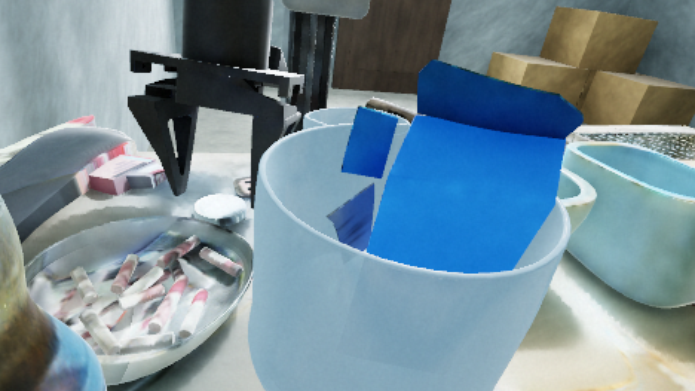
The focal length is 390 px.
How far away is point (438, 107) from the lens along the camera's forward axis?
0.487 feet

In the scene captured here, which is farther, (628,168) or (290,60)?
(290,60)

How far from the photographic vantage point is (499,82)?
12.8 centimetres

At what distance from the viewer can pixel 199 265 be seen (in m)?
0.24

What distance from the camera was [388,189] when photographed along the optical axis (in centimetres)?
14.1

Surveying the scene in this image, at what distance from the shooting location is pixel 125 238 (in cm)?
25.2

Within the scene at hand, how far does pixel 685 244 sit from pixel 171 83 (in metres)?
0.38

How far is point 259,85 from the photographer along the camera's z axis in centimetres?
30.4

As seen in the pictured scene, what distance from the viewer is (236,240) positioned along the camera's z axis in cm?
25.7

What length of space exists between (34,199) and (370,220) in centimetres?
23.7

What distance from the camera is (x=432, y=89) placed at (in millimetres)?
146

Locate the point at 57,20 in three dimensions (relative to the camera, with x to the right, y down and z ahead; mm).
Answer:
(-570, -344, 781)

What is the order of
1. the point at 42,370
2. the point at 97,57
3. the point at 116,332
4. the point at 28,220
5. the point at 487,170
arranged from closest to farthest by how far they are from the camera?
1. the point at 42,370
2. the point at 487,170
3. the point at 116,332
4. the point at 28,220
5. the point at 97,57

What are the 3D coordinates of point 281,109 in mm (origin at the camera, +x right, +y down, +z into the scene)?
(-42, -54, 249)

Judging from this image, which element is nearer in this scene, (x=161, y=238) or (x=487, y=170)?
(x=487, y=170)

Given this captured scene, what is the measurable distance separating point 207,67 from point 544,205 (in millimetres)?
208

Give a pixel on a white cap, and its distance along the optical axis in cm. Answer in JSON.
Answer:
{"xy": [229, 214], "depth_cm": 29.8}

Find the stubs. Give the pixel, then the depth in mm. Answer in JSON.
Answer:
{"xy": [141, 286], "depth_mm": 212}

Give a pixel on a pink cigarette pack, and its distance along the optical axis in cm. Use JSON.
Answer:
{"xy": [131, 171], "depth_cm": 32.2}

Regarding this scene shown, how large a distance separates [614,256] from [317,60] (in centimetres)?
75.6
